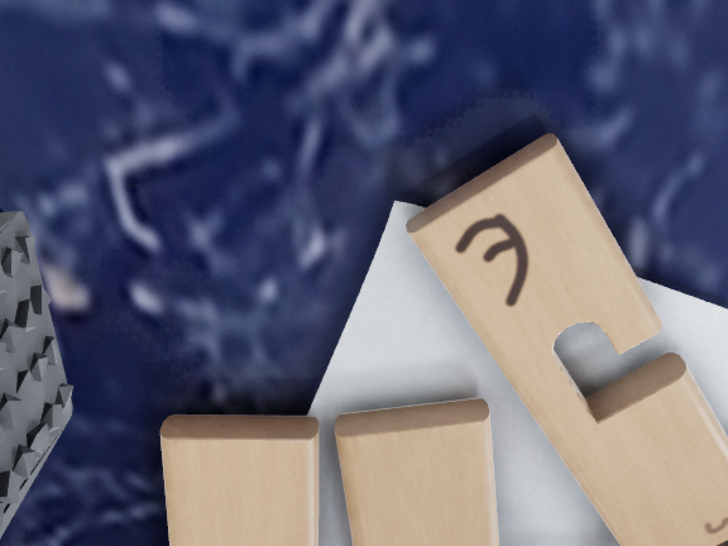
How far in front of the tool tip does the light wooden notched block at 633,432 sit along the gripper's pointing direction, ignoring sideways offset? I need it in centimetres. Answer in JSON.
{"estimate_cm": 4.5}

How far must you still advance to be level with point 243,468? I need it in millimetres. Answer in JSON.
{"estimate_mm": 45}

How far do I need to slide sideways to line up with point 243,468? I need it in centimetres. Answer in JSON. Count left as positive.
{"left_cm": 3.0}

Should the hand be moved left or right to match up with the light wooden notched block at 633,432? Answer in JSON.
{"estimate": "right"}

